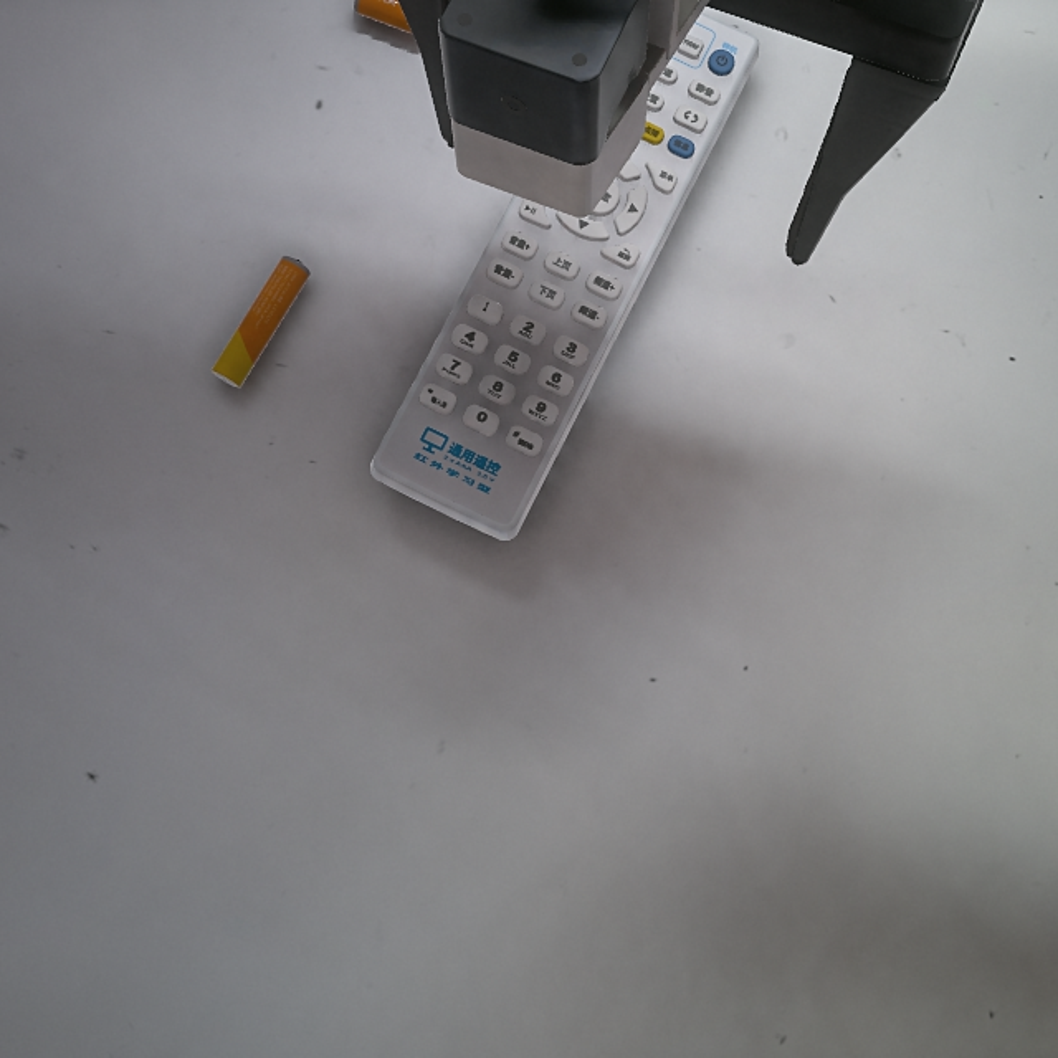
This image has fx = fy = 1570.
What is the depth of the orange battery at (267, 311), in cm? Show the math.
Physical size ≈ 4.4 cm
Endpoints: (224, 381), (299, 261)
Apparent size = √((299 - 224)² + (381 - 261)²) = 142 px
Depth = focal length · physical size / apparent size = 1570 · 4.4 / 142 = 48.6 cm
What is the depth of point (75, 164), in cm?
49.8
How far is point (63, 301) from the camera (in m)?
0.490
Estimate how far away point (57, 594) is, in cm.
47.5
